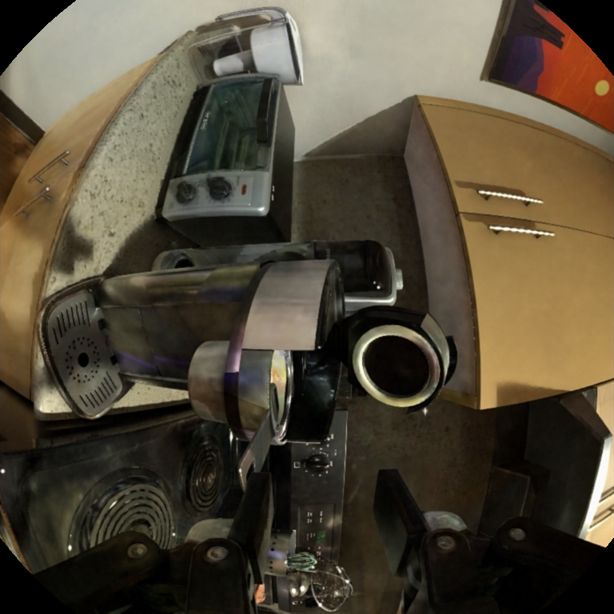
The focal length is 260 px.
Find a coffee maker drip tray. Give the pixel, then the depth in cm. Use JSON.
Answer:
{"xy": [81, 333], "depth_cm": 23.8}

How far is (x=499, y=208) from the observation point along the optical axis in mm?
469

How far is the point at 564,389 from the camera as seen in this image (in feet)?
1.181

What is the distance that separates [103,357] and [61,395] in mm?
81

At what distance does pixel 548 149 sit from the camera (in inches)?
19.05

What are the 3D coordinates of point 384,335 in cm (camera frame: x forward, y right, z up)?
(20.3, 6.2, -2.2)

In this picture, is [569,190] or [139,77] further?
[569,190]

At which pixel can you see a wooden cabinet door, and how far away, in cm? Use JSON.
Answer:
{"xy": [73, 155], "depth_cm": 33.4}

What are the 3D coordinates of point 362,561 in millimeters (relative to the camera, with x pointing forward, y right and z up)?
(570, 183, -838)

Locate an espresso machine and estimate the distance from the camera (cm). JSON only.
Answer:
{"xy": [209, 356], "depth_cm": 18.5}

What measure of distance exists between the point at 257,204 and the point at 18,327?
18.48 inches

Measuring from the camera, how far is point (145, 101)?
309mm

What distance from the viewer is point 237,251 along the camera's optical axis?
45.2cm

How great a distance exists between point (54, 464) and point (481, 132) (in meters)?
1.061

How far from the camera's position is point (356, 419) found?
693 mm

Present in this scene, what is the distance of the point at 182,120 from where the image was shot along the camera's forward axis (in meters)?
0.435

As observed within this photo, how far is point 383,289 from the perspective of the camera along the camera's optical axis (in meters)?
0.378

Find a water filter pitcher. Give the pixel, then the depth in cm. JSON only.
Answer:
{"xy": [225, 60], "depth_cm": 39.4}

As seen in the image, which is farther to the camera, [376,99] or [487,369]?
[376,99]

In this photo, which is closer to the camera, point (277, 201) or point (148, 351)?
point (148, 351)

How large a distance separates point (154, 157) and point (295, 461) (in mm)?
717
